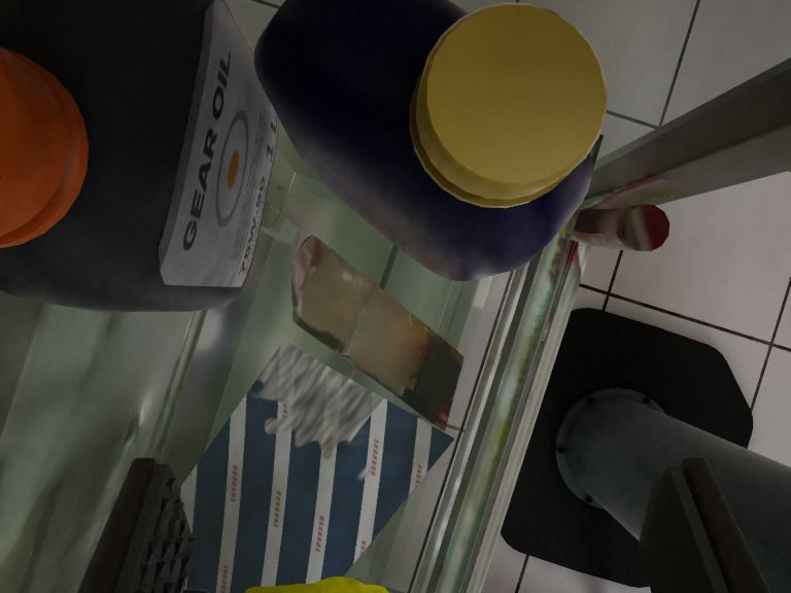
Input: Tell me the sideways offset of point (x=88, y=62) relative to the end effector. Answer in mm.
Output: For point (x=88, y=62): 80 millimeters left.
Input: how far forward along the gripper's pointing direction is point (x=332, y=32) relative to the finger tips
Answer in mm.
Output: Approx. 130 millimeters.
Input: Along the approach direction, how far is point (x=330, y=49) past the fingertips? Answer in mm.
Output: About 126 millimeters along the axis.
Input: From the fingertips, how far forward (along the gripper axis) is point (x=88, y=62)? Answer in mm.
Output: Around 98 millimeters forward.
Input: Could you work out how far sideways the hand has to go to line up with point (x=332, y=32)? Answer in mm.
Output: Roughly 22 millimeters left for point (x=332, y=32).
